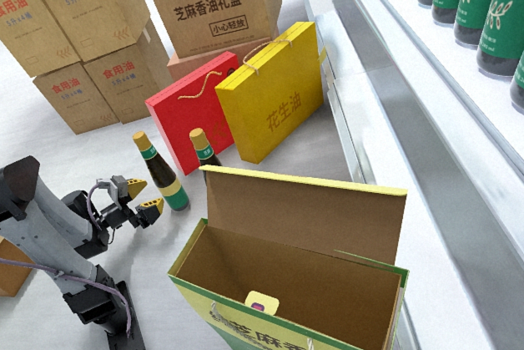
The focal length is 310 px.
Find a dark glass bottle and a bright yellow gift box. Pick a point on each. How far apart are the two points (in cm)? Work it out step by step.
Dark glass bottle: pixel (159, 174), depth ≈ 79.2 cm
Bright yellow gift box: pixel (250, 111), depth ≈ 83.0 cm
Offset in the image plane ≈ 29.2 cm
Depth offset = 83.0 − 79.2 = 3.8 cm
Distance = √(offset in the image plane² + depth offset²) = √(29.2² + 3.8²) = 29.4 cm
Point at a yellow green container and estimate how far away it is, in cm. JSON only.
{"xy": [249, 336], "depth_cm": 40.5}
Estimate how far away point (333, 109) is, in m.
0.842
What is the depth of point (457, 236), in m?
0.490
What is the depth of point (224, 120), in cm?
96.5
